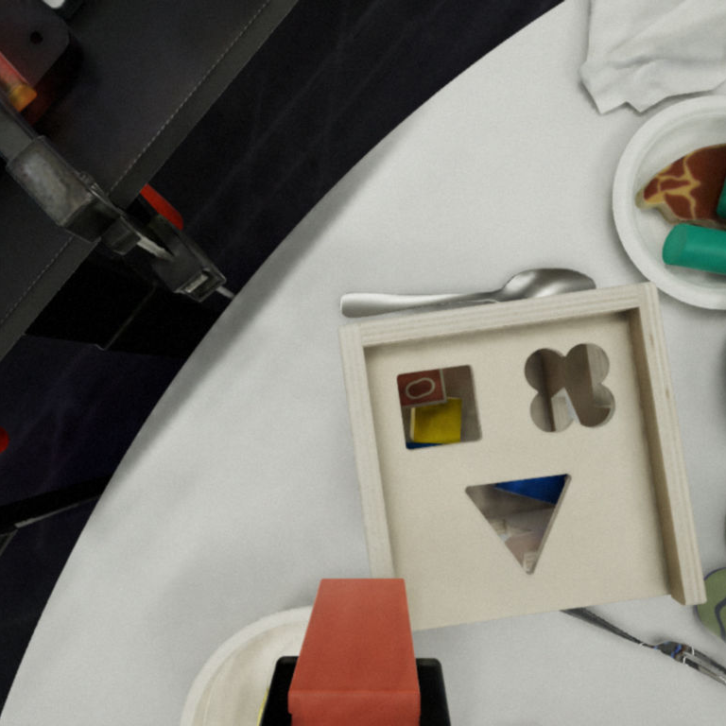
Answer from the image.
Operator: What's the distance between the gripper's fingertips and the spoon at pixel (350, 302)?
Robot: It's 25.7 cm.
Operator: Tell me if the green cylinder at pixel (709, 243) is further right than the fingers. Answer yes or no.
Robot: yes
Operator: What's the distance from the claw tips to the wooden toy box at pixel (613, 373)?
Robot: Close to 16.7 cm.
